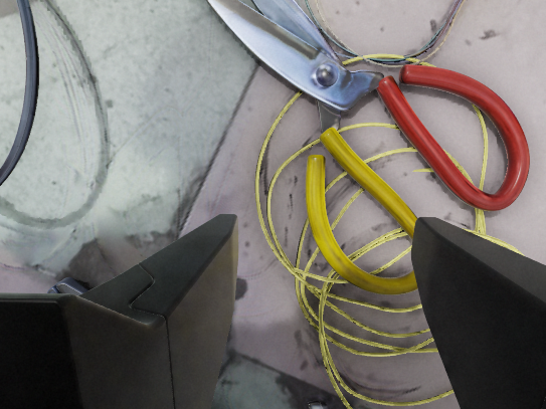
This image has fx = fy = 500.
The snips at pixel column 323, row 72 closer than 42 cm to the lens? yes
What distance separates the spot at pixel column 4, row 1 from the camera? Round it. 25 cm
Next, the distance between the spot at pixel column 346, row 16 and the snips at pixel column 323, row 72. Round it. 4 cm
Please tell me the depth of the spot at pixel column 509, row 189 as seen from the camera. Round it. 27 cm
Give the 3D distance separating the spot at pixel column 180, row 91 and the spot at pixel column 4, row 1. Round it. 10 cm
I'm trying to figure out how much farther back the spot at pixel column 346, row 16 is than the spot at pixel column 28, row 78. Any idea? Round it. 7 cm
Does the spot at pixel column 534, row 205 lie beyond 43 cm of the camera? no
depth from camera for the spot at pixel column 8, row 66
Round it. 26 cm
